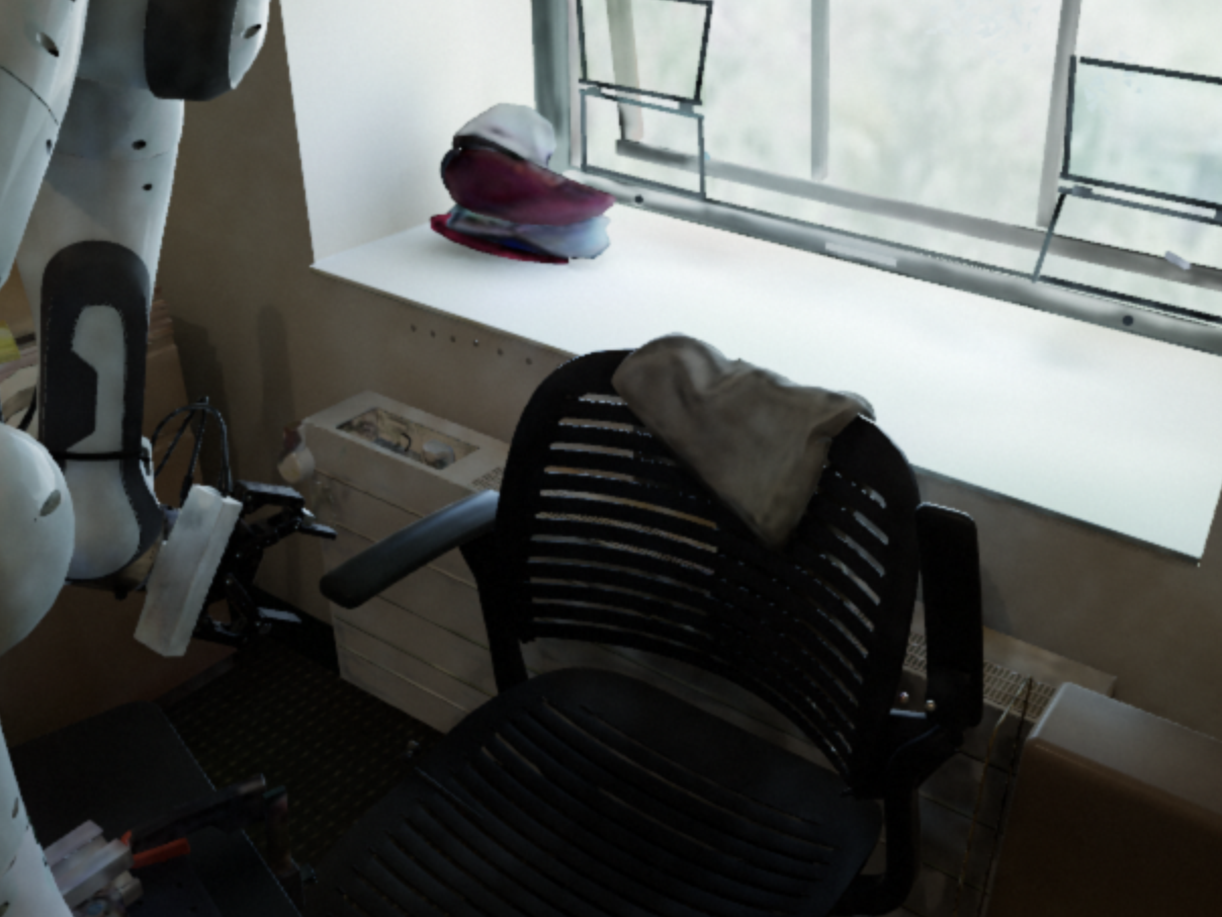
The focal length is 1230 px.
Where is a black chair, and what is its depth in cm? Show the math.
Pixel: (612, 883)
Endpoints: (407, 526), (834, 916)
Span in pixels = sqrt((834 - 407)^2 + (916 - 526)^2) = 578 px
Physical span: about 55.5 cm
Depth = focal length * physical span / span in pixels = 1230 * 55.5 / 578 = 118.1 cm
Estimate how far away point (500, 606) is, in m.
1.329
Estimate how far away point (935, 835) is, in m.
1.316
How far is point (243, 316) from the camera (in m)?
1.836
